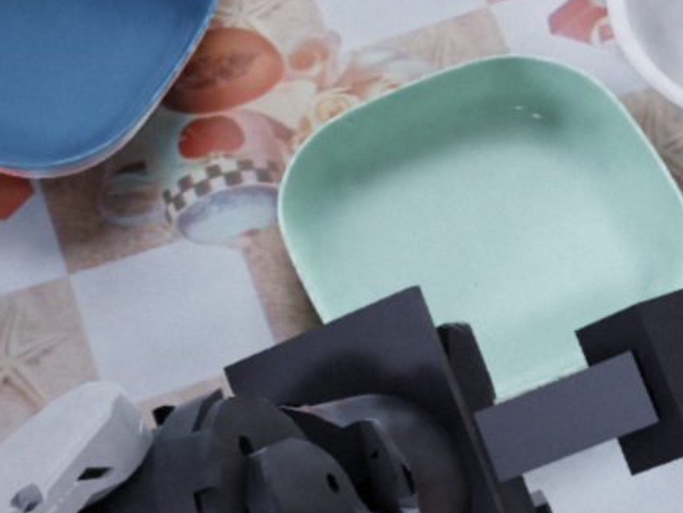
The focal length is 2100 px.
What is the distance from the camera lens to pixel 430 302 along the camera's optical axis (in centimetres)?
80.0

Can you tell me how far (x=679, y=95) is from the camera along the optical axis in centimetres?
78.9

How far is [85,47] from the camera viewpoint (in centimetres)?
88.1

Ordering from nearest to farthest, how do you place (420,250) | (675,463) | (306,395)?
(306,395) < (675,463) < (420,250)

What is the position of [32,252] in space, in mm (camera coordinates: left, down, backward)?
(122, -2, -832)

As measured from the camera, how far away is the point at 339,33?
87.9 centimetres

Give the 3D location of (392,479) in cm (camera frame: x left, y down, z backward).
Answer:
(-1.3, 5.5, -52.1)

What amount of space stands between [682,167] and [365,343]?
10.53 inches

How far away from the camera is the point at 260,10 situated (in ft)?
2.915

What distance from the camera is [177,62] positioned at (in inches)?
34.25

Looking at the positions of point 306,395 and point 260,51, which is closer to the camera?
point 306,395

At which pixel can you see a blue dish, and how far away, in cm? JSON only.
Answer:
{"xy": [79, 29], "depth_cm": 88.7}

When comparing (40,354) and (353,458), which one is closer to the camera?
(353,458)

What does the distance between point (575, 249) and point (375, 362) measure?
22.6 centimetres

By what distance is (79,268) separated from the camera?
2.713 ft

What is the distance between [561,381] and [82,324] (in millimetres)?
297

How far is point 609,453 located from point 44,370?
216mm

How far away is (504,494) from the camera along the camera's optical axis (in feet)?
1.961
